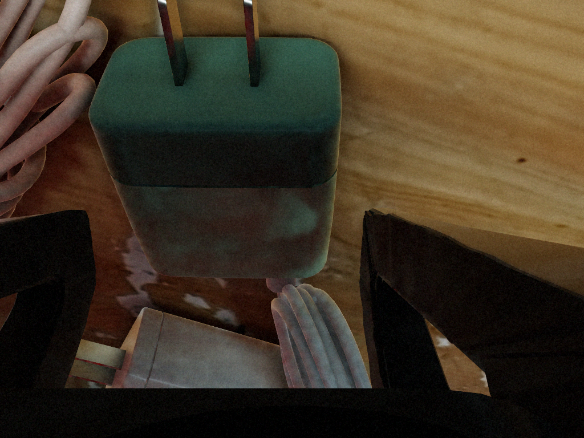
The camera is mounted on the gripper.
In the comparison between the plug seen at (262, 125) and the spot at pixel (239, 366), the closer to the camera is the plug seen at (262, 125).
By my estimate, the spot at pixel (271, 65) is 9.4 centimeters from the camera.
The spot at pixel (498, 402) appears at a camera distance of 1.8 centimeters.
